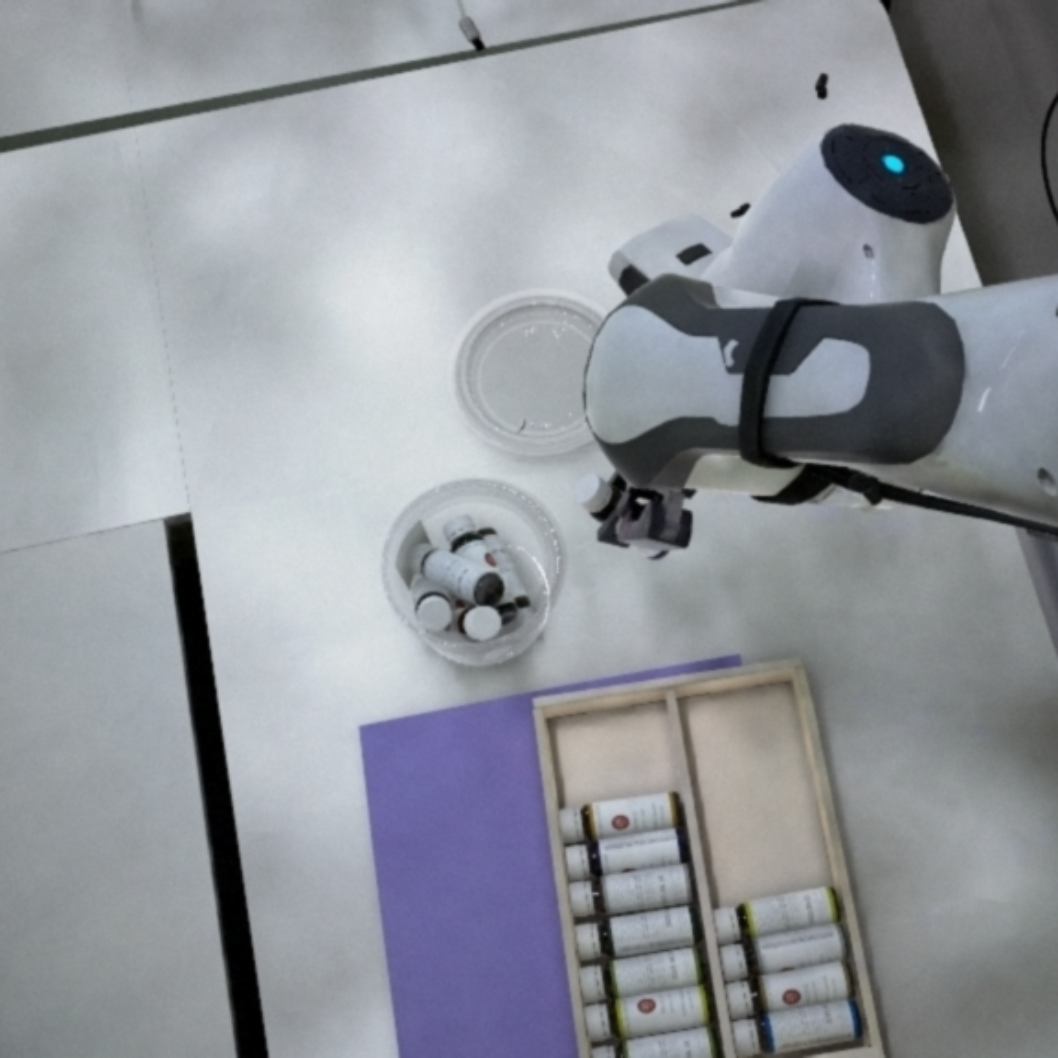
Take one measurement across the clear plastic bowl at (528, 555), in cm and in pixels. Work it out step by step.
Real size: about 12.5 cm
Edges: (438, 655), (501, 479)
Size in the image = sqrt((501 - 438)^2 + (655 - 479)^2) = 187 px
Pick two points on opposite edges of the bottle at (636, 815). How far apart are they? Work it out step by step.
Real size: about 6.4 cm
Edges: (582, 823), (681, 809)
Size in the image = sqrt((681 - 582)^2 + (823 - 809)^2) = 100 px
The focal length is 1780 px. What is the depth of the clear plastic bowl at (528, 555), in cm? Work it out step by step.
Distance from the camera = focal length * real size / size in the image = 1780 * 12.5 / 187 = 119.0 cm
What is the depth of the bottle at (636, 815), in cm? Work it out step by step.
Distance from the camera = focal length * real size / size in the image = 1780 * 6.4 / 100 = 113.9 cm
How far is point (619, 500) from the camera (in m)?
1.087
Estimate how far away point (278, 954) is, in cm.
113.9
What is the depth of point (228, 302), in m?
1.321
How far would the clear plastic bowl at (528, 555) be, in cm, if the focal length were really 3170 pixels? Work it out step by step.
Distance from the camera = focal length * real size / size in the image = 3170 * 12.5 / 187 = 211.9 cm
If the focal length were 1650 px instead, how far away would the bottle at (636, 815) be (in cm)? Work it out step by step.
Distance from the camera = focal length * real size / size in the image = 1650 * 6.4 / 100 = 105.6 cm
